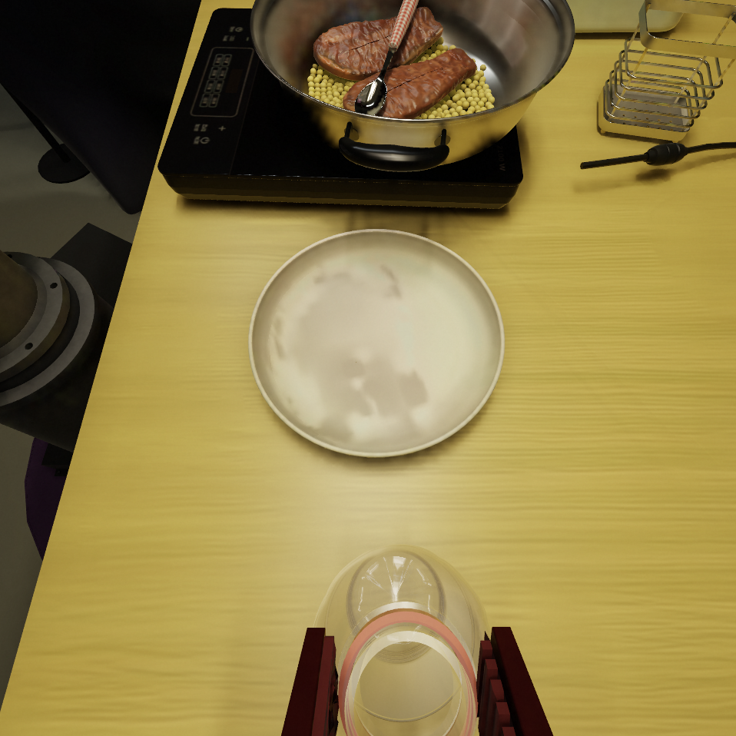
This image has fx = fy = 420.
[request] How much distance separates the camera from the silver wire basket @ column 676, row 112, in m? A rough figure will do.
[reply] 0.48 m
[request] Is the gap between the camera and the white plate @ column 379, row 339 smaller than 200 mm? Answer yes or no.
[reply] no
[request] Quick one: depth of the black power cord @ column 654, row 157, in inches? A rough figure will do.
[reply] 17 in
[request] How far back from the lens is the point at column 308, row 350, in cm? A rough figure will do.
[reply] 37 cm
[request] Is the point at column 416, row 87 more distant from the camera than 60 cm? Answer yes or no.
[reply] no
